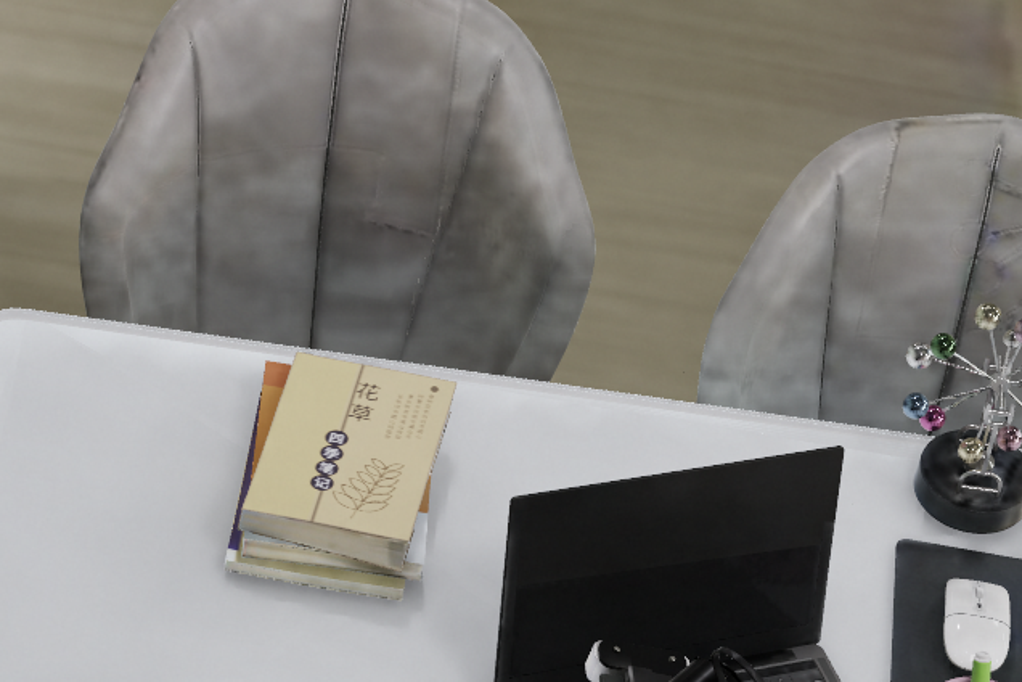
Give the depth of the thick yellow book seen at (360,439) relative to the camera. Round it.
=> 3.9 m
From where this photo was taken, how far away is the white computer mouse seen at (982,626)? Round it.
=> 3.9 m
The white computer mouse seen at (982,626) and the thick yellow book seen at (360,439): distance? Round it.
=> 0.5 m
